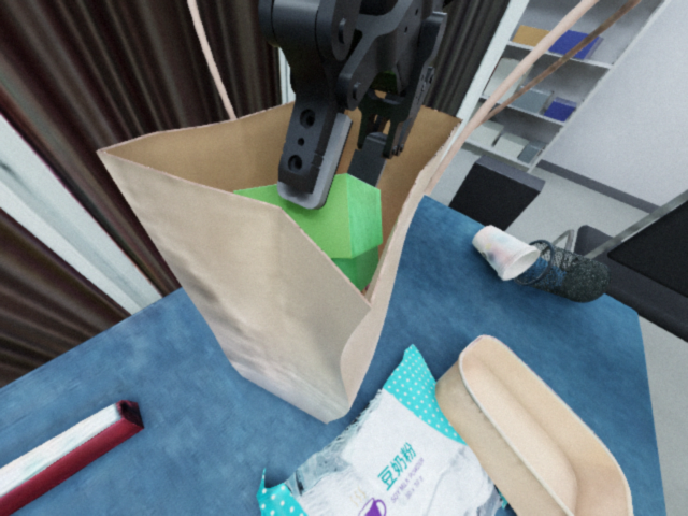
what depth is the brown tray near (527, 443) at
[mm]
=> Approx. 244 millimeters.
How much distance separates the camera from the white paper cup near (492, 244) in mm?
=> Approx. 425 millimeters.
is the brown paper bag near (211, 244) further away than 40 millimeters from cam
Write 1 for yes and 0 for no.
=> 1
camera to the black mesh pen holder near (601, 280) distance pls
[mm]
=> Approx. 366 millimeters.
